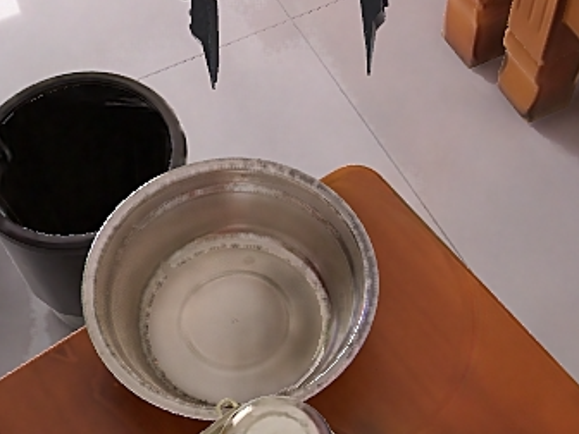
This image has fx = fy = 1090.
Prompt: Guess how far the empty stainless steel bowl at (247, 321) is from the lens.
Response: 865 mm

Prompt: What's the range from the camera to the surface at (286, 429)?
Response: 619 mm

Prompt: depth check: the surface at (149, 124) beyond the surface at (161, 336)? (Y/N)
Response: Y

